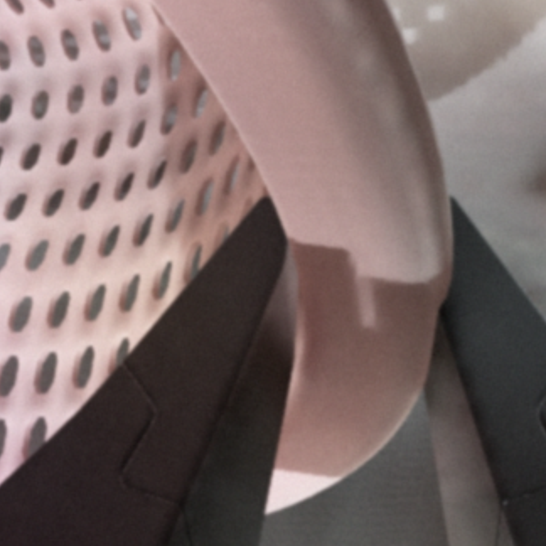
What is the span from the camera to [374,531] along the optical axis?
345mm

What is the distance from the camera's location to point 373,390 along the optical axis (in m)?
0.135

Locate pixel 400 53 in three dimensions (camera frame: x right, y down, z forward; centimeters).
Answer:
(0.9, -1.6, 8.8)

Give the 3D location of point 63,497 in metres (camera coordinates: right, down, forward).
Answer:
(-0.016, 0.017, 0.095)

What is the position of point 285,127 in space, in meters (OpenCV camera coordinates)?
(0.001, -0.011, 0.092)

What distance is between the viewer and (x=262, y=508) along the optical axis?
0.129 m

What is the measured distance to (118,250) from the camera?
0.750 ft

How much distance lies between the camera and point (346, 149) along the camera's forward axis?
9.2 cm

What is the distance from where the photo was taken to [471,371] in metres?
0.107

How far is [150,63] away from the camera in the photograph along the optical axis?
24.3 cm

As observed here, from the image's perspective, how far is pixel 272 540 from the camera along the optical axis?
337 millimetres

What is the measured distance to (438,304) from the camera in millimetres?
116
